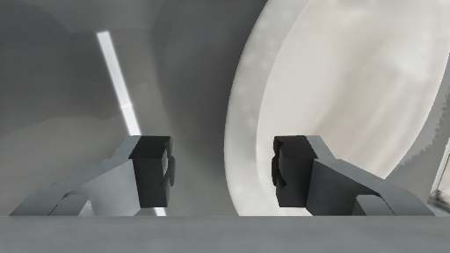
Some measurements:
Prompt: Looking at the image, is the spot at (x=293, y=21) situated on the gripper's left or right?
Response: Right, that's it.

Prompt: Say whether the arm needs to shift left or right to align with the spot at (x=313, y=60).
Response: Easy: right.

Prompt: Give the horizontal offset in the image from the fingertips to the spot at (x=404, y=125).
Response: It comes to 11.1 centimeters right.

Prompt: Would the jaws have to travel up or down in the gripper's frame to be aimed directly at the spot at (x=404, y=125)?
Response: Shift down.

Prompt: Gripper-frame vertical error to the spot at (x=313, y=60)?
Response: Move 1.6 centimeters up.

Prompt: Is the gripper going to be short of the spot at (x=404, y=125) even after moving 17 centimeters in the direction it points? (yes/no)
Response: No.

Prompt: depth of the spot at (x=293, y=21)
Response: About 8.8 centimeters.

